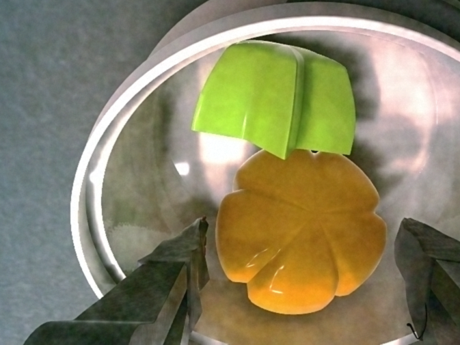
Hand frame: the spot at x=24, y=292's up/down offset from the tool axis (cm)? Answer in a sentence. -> Measured in the wrist cam image, the spot at x=24, y=292's vertical distance from the end effector's aim line is 5.3 cm down.
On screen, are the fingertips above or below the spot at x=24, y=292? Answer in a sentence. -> The fingertips appear above the spot at x=24, y=292 in the picture.
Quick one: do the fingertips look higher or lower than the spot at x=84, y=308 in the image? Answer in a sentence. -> The fingertips are higher in the image.
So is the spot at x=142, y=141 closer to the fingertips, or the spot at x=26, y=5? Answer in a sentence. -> Out of the spot at x=142, y=141 and the spot at x=26, y=5, the TCP is closer to the spot at x=142, y=141.
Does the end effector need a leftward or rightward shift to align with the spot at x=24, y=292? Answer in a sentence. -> The spot at x=24, y=292 lies to the gripper's left.
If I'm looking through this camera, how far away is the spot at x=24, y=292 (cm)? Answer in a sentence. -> The spot at x=24, y=292 sits 23.2 cm from the camera.
